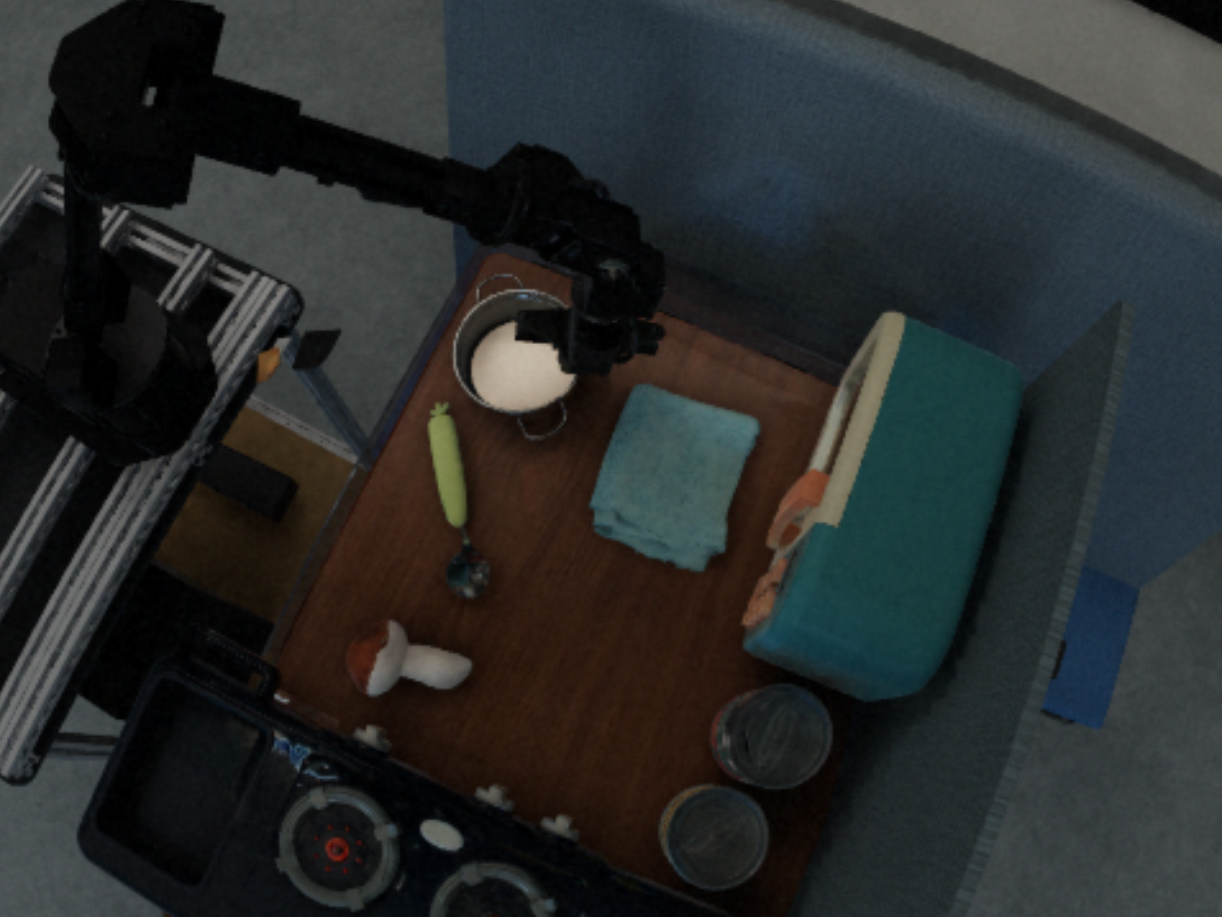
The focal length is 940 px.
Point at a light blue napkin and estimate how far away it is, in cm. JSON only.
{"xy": [659, 500], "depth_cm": 67.2}
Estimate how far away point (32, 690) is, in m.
0.64
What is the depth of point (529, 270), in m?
0.74
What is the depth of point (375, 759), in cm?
58.6
